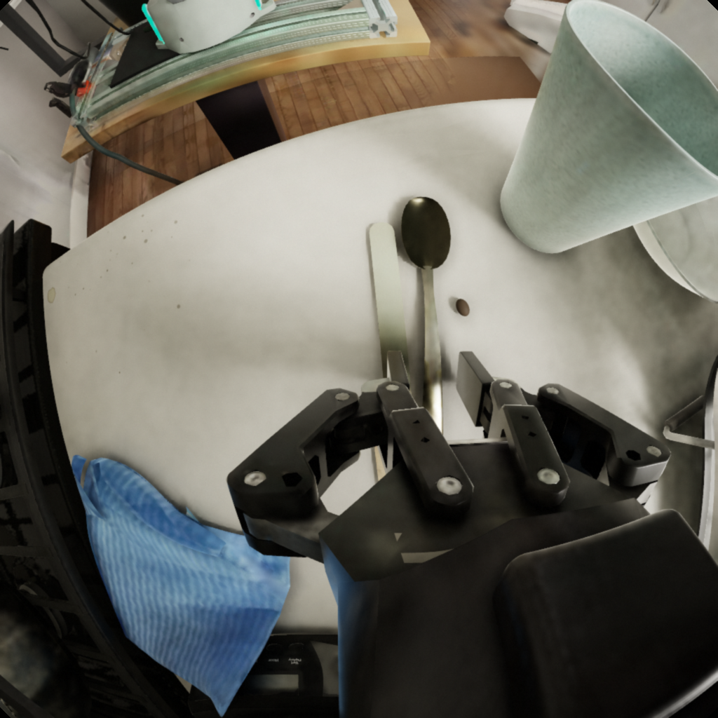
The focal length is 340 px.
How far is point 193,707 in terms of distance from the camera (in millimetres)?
128

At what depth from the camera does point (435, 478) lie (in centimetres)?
7.4

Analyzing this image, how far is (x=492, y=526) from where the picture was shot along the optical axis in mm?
66

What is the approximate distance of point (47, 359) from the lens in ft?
0.67

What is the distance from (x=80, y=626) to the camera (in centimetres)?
20.8

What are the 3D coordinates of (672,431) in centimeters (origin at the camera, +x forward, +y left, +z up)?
(17.2, -22.7, -5.2)

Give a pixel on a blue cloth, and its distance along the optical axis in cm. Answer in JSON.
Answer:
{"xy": [214, 632], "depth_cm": 16.3}

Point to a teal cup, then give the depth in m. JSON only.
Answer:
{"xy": [660, 115], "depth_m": 0.088}

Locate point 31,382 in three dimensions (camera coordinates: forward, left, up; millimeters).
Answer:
(189, 264, -19)

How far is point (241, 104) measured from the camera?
1.399 ft

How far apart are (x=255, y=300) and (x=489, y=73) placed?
68.90 inches

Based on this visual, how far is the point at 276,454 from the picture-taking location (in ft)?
0.30

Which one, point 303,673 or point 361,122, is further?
point 361,122

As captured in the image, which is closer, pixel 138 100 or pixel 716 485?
pixel 716 485

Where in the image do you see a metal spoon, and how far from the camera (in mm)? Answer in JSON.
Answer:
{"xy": [429, 218], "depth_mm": 183}

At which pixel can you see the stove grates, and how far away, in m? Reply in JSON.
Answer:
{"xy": [47, 531], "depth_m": 0.153}

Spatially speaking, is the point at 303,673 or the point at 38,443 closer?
the point at 303,673

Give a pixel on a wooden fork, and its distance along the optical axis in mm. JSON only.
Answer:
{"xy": [392, 299], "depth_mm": 181}

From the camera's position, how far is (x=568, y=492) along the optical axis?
0.07 m

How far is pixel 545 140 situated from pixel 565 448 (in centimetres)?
12.3

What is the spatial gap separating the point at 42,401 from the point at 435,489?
0.29m

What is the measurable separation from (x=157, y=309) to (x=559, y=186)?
22.6 cm
